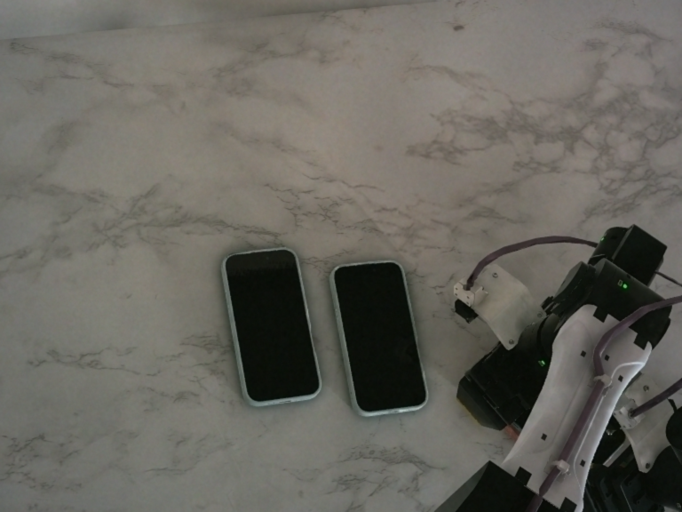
<question>Find the distance between point [19, 318] and the camera.</question>
<answer>1.24 m.</answer>
<question>How far does the light blue phone case located at [337, 312] lie from the point of view of this shot?</question>
<answer>1.30 m.</answer>
<question>Point [638, 121] to the light blue phone case located at [337, 312], how far?</question>
<answer>0.42 m.</answer>
<question>What's the spatial distance between the black phone located at [257, 284] and point [562, 157]?</question>
<answer>0.37 m.</answer>
<question>how far away is point [3, 438] from the camera in this shot</question>
<answer>1.20 m.</answer>
<question>Point [202, 125] — depth?</question>
<answer>1.35 m.</answer>
